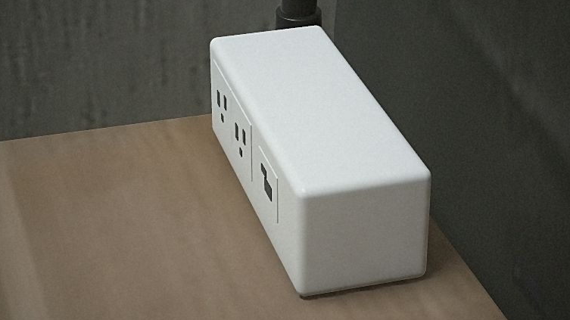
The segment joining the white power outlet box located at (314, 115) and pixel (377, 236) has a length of 59 mm.
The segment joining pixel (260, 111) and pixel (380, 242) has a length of 74 mm.
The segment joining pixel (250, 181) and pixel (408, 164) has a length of 82 mm.
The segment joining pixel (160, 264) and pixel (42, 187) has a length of 79 mm.
